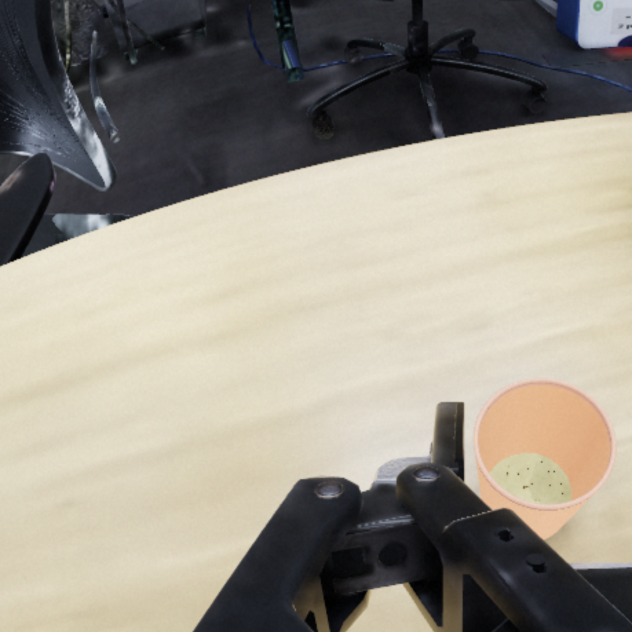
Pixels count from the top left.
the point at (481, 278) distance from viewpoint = 0.26 meters.
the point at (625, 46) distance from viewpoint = 1.68 meters.
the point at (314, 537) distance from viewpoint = 0.10 meters.
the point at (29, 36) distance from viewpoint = 0.55 meters.
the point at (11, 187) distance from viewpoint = 0.48 meters.
